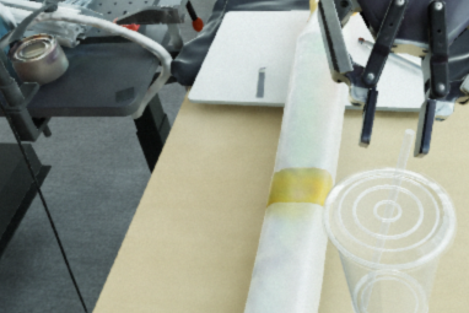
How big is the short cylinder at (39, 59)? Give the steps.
Physical span: about 6.6 cm
Edges: (16, 71), (61, 48)
Apparent span = sqrt((61 - 16)^2 + (71 - 48)^2) = 51 px
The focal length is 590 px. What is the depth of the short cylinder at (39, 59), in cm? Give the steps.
Depth = focal length * physical span / apparent span = 590 * 6.6 / 51 = 76.4 cm
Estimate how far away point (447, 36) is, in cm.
39.5
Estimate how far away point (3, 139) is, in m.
1.965
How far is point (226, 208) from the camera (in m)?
0.624
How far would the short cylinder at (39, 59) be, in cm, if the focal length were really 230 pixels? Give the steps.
Depth = focal length * physical span / apparent span = 230 * 6.6 / 51 = 29.8 cm
